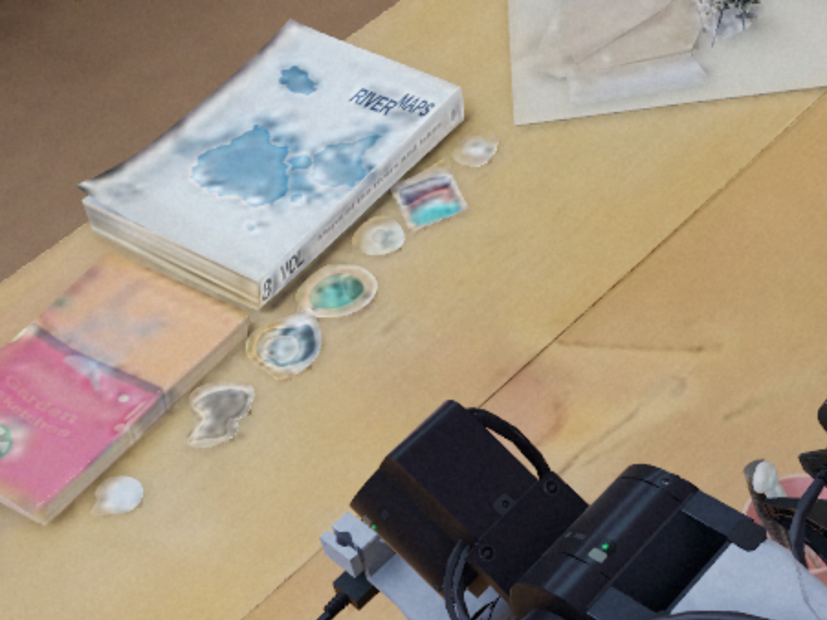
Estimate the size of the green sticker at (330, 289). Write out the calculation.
Real span ≈ 6.7 cm
Edges: (297, 289), (375, 289)
Apparent span = 375 − 297 = 78 px
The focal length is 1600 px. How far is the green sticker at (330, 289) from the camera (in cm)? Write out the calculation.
Depth = focal length × real span / apparent span = 1600 × 6.7 / 78 = 137.4 cm
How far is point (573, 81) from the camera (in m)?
1.46
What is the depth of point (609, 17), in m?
1.51
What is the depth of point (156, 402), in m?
1.24
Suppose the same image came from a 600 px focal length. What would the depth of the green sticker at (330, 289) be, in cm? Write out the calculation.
Depth = focal length × real span / apparent span = 600 × 6.7 / 78 = 51.5 cm
